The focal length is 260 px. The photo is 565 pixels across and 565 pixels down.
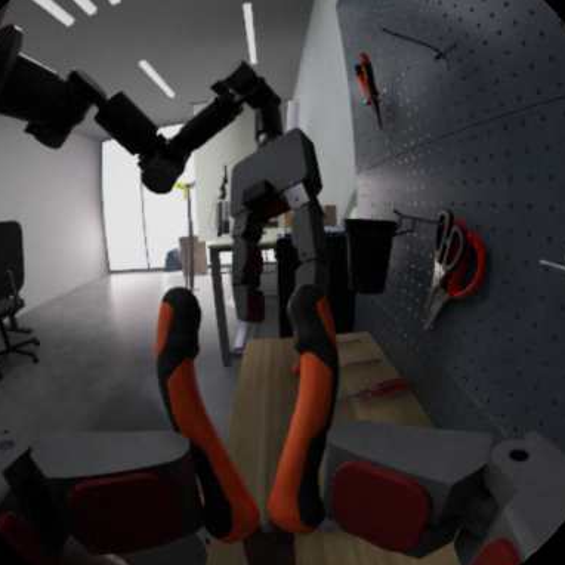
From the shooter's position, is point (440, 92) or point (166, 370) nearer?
point (166, 370)

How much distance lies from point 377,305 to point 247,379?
0.323 meters

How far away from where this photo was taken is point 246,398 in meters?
0.408

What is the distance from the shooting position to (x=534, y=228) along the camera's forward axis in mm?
147

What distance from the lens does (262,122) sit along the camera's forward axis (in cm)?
39.7

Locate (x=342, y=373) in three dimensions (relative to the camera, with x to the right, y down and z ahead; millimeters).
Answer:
(113, 171, 467)

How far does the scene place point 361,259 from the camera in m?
0.392

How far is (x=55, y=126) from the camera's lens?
300 mm

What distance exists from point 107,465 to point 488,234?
0.322 metres

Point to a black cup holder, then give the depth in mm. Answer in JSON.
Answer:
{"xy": [363, 266], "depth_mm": 394}

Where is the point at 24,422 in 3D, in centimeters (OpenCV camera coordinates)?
(-141.6, 80.1, 79.5)

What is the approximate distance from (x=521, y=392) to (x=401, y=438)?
21.7 centimetres

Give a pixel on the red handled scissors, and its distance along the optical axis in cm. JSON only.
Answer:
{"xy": [456, 275], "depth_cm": 26.1}

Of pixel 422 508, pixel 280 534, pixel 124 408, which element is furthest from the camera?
pixel 124 408

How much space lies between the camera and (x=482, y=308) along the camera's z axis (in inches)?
8.95

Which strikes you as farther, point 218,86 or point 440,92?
point 218,86

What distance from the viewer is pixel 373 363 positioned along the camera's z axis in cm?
49.0

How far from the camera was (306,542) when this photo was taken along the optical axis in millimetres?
169

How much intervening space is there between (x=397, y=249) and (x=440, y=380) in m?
0.246

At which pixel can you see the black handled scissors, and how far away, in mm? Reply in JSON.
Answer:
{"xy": [445, 252], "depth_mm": 255}

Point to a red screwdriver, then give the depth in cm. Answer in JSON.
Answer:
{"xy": [392, 388], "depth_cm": 38.4}
